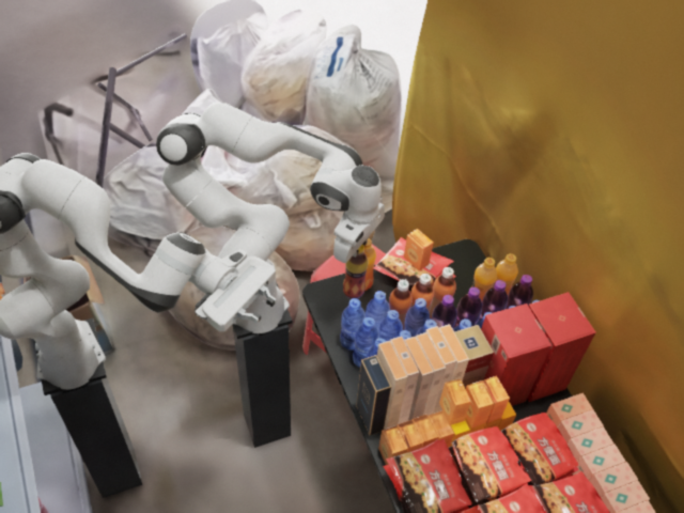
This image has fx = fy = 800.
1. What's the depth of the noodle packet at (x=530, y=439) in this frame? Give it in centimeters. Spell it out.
two hundred one centimetres
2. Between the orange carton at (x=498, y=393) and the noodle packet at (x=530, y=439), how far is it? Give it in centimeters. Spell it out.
fourteen centimetres
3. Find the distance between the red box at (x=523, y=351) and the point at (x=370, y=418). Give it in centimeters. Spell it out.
forty-four centimetres
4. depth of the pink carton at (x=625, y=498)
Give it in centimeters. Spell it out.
one hundred ninety-eight centimetres
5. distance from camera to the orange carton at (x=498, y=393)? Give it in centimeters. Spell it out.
two hundred two centimetres
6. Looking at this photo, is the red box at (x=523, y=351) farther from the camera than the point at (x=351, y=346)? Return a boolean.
false
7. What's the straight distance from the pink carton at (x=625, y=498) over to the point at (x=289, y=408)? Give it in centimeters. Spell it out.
one hundred twenty centimetres
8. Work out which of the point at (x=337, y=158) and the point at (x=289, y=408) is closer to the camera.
the point at (x=337, y=158)
